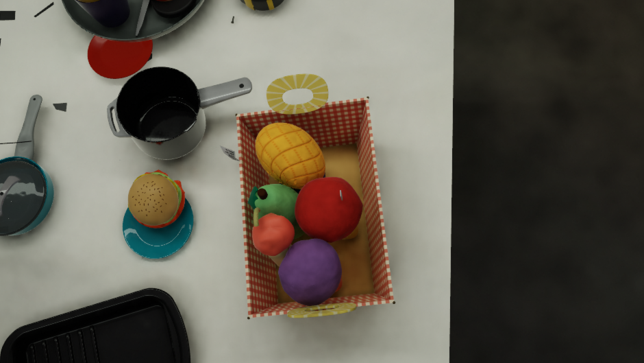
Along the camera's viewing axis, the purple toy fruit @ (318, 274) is 759 mm out.
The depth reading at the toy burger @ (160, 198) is 870 mm.
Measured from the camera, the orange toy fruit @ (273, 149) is 797 mm away.
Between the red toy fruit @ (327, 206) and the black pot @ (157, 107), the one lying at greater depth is the black pot.
